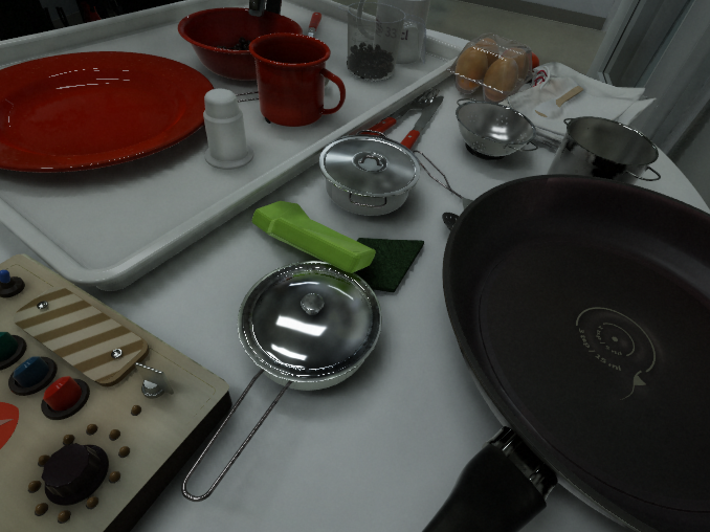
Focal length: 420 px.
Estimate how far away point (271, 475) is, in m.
0.247
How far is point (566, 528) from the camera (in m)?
0.245
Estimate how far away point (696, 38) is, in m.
1.134
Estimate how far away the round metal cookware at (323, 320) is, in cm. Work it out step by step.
True size ~ 9.5 cm
Opposite edges: (242, 320), (380, 320)
Apparent size = 380 - 242 = 138 px
Distance from the camera = focal length * true size / apparent size = 420 * 9.5 / 138 = 28.9 cm
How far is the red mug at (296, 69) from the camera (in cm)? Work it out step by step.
True size ~ 11.3 cm
Opposite edges: (290, 33), (307, 125)
Apparent size = sqrt((307 - 290)**2 + (125 - 33)**2) = 94 px
Distance from the camera = focal length * true size / apparent size = 420 * 11.3 / 94 = 50.5 cm
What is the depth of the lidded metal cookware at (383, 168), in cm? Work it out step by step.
True size ~ 9.8 cm
Opposite edges: (319, 160), (419, 173)
Apparent size = sqrt((419 - 319)**2 + (173 - 160)**2) = 101 px
Distance from the camera = focal length * true size / apparent size = 420 * 9.8 / 101 = 40.8 cm
